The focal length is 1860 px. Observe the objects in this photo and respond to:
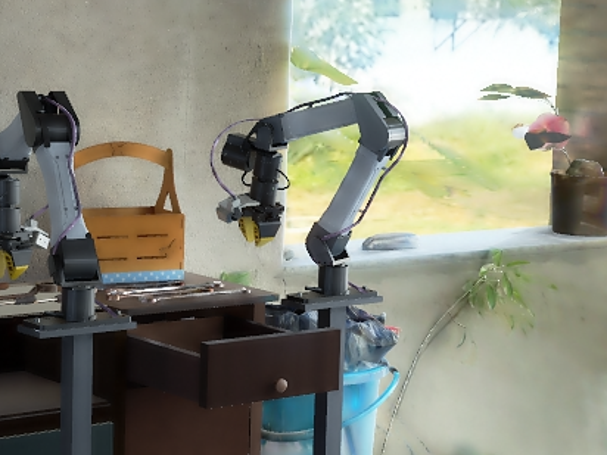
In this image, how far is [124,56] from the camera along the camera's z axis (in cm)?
407.4

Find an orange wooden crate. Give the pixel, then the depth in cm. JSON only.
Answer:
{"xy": [162, 256], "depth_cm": 407.3}

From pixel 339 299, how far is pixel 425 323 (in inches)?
37.89

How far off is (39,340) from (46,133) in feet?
1.898

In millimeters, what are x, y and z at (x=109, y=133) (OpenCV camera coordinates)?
(-424, -206, 4074)

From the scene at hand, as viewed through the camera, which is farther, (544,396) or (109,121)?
(544,396)

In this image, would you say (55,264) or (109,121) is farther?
(109,121)

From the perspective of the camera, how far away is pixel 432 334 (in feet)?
15.639

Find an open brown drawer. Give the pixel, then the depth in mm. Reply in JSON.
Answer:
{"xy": [184, 370], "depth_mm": 3539}

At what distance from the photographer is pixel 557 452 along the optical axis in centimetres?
512.8

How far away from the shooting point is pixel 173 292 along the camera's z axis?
12.518 ft

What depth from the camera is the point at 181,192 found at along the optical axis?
13.832 ft

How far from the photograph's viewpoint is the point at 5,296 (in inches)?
144.14

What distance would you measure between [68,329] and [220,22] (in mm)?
1079

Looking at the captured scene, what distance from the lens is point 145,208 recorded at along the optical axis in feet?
13.424

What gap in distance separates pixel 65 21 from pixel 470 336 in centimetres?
148.5

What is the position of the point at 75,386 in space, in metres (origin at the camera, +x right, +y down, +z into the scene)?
(-0.423, 0.296, 3.449)

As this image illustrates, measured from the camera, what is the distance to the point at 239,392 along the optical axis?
3535 millimetres

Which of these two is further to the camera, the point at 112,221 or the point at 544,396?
the point at 544,396
